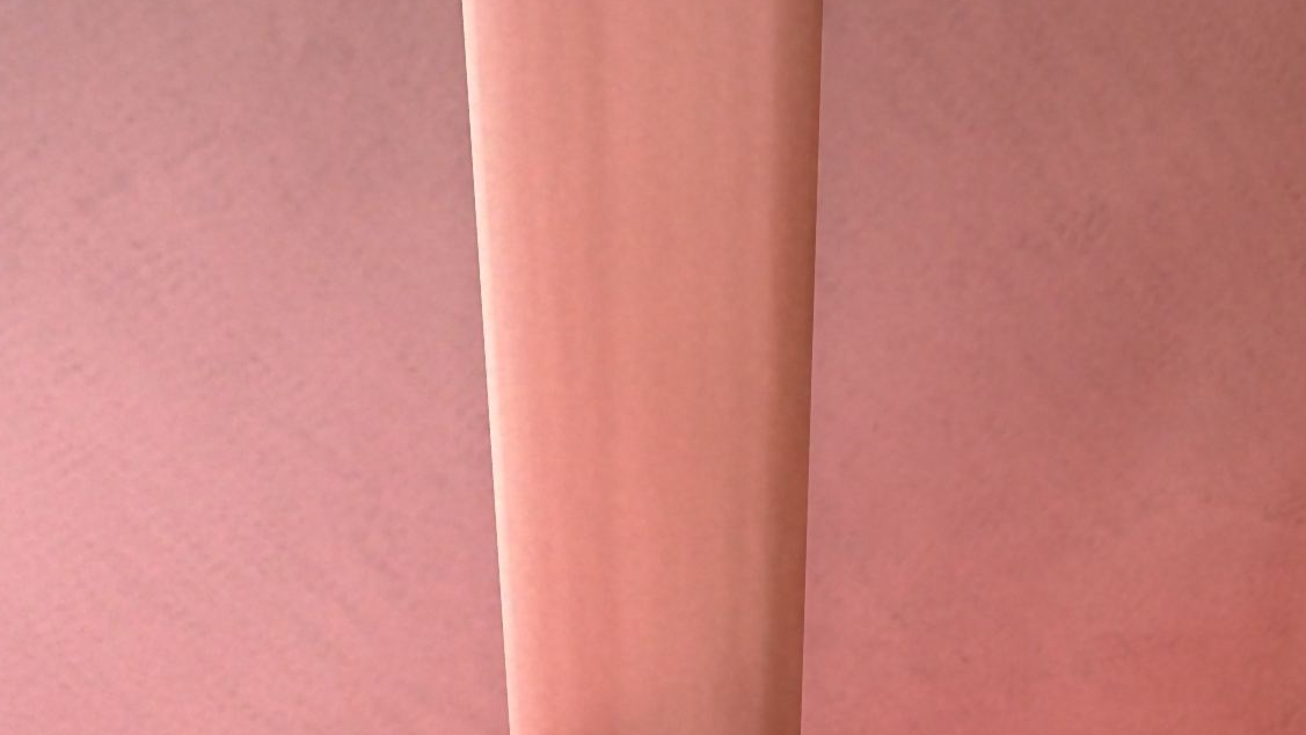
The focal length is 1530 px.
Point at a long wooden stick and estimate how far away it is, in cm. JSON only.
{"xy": [681, 195], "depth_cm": 14.1}
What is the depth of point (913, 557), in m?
0.24
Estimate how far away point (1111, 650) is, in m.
0.25
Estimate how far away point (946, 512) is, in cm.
24.2
